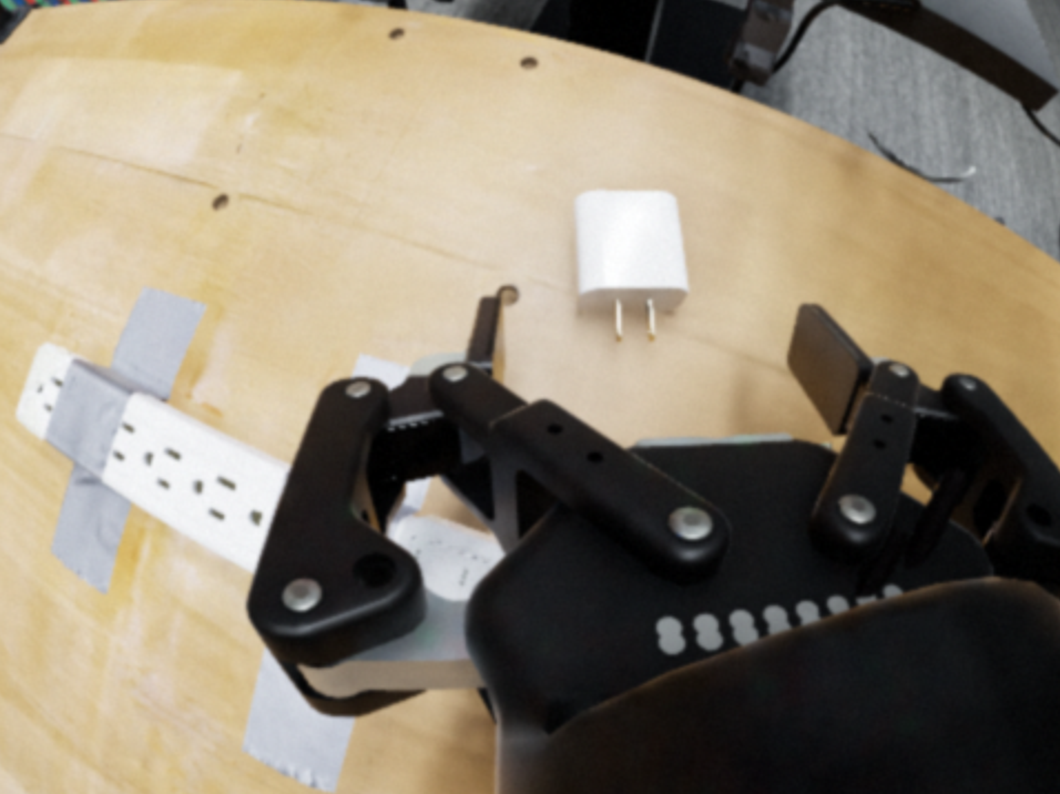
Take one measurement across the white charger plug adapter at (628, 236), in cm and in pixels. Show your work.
Physical size ≈ 4.8 cm
Edge pixels: (626, 190), (633, 312)
Apparent size = √((633 − 626)² + (312 − 190)²) = 122 px
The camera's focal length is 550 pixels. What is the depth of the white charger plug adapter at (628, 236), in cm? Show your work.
Distance = focal length × physical size ÷ apparent size = 550 × 4.8 ÷ 122 = 21.6 cm
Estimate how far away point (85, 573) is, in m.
0.185
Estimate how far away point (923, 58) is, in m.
1.281
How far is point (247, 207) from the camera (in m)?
0.234
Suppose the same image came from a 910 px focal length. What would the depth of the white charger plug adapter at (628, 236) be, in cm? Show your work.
Distance = focal length × physical size ÷ apparent size = 910 × 4.8 ÷ 122 = 35.8 cm
